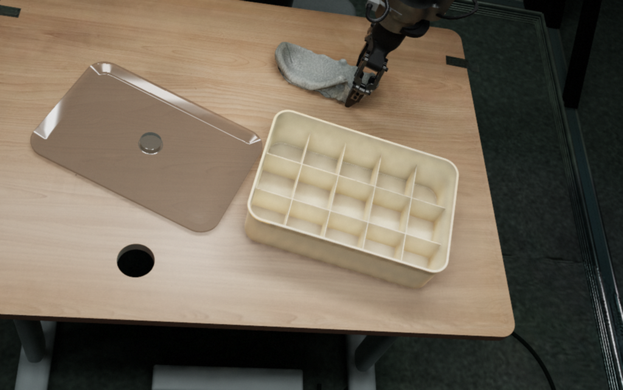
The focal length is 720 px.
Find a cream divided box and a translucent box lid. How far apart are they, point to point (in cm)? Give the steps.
Cream divided box: pixel (401, 233), depth ~ 103.6 cm
Translucent box lid: pixel (180, 166), depth ~ 106.6 cm
Difference in the image plane ~ 33.6 cm
Depth difference = 106.6 - 103.6 = 3.0 cm
Distance = sqrt(difference in the image plane**2 + depth difference**2) = sqrt(33.6**2 + 3.0**2) = 33.7 cm
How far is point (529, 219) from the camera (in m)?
1.959
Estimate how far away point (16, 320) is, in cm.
126.7
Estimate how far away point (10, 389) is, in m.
1.465
